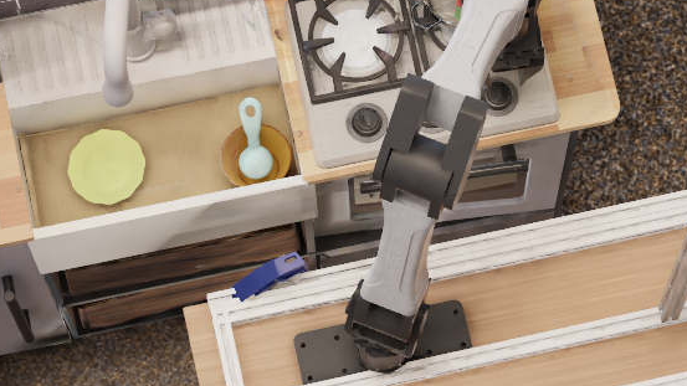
Could you tell me the width of the yellow green plate at (100, 175)?
about 0.09 m
Find the depth of the yellow green plate at (100, 175).
about 3.29 m
In the actual world, the faucet at (116, 46) is how far from the tap lever at (163, 27)?
about 0.21 m
Checking: how far is the tap lever at (163, 27) from my camera right now?
about 3.19 m
